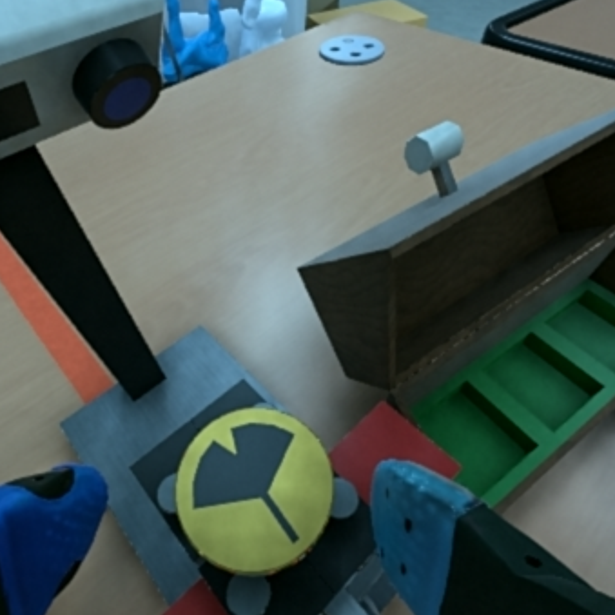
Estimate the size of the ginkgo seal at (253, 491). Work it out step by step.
True size ≈ 3.9 cm
Opposite edges: (196, 549), (313, 432)
Apparent size = √((313 - 196)² + (549 - 432)²) = 165 px
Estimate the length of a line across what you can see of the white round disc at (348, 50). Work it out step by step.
True size ≈ 8.1 cm
Opposite edges: (319, 50), (384, 50)
Apparent size = 384 - 319 = 65 px
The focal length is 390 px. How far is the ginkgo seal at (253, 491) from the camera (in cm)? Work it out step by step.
Depth = focal length · true size / apparent size = 390 · 3.9 / 165 = 9.2 cm
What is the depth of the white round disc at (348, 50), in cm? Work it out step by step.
Depth = focal length · true size / apparent size = 390 · 8.1 / 65 = 48.6 cm
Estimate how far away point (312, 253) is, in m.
0.299
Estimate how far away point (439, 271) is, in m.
0.214
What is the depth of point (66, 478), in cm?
8.2
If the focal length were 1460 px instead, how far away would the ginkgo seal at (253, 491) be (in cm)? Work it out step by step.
Depth = focal length · true size / apparent size = 1460 · 3.9 / 165 = 34.5 cm
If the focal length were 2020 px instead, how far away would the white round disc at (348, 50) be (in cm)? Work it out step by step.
Depth = focal length · true size / apparent size = 2020 · 8.1 / 65 = 251.7 cm
